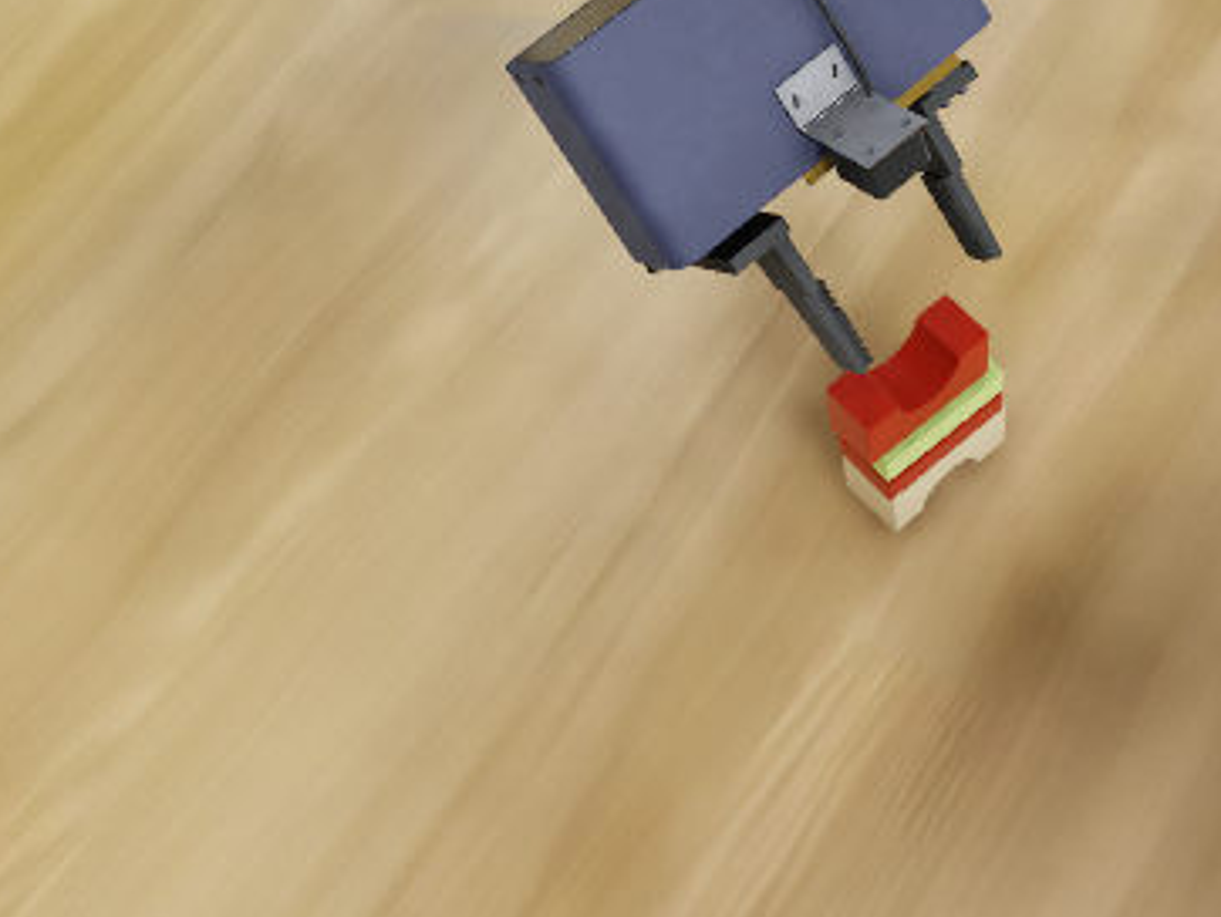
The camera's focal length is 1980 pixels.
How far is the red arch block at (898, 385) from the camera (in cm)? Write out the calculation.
Physical size ≈ 6.6 cm
Edge pixels: (839, 434), (977, 323)
Size in pixels = √((977 - 839)² + (434 - 323)²) = 177 px
Distance = focal length · physical size / size in pixels = 1980 · 6.6 / 177 = 73.8 cm
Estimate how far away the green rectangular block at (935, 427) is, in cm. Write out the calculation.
Physical size ≈ 6.2 cm
Edge pixels: (884, 475), (1001, 368)
Size in pixels = √((1001 - 884)² + (475 - 368)²) = 159 px
Distance = focal length · physical size / size in pixels = 1980 · 6.2 / 159 = 77.2 cm
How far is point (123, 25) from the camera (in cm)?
100.5
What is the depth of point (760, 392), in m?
0.837
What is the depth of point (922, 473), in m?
0.770
